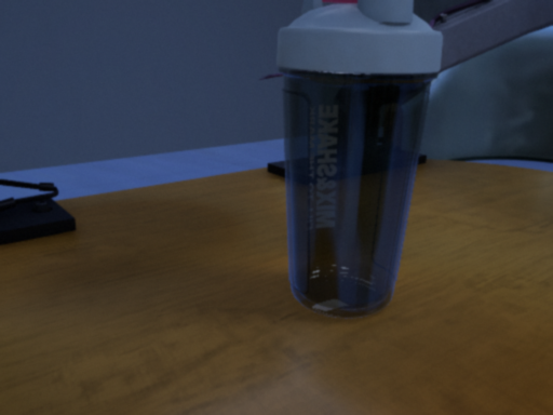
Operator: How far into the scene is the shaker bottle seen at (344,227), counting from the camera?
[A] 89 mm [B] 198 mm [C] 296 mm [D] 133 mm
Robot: C
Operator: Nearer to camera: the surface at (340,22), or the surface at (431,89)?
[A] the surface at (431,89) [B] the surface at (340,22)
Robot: B
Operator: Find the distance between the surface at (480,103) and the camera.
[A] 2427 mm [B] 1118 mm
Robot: B
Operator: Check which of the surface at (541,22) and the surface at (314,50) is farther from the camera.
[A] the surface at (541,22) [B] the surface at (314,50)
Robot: A
